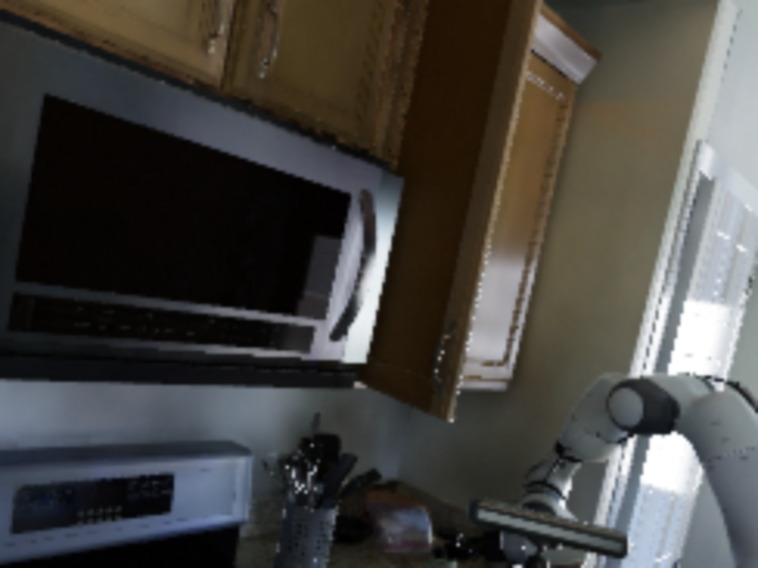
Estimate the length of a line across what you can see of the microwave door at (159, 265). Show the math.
Actual span ~ 37.9 cm
Endpoints: (145, 359), (186, 93)
Apparent span = sqrt((186 - 145)**2 + (359 - 93)**2) = 269 px
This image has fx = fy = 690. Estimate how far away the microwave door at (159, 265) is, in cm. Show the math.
Depth = focal length * actual span / apparent span = 690 * 37.9 / 269 = 97.2 cm
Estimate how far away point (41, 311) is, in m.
0.874
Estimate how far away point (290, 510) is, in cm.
156.3
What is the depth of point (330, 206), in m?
1.177
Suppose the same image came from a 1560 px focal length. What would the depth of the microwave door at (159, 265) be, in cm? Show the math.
Depth = focal length * actual span / apparent span = 1560 * 37.9 / 269 = 219.8 cm
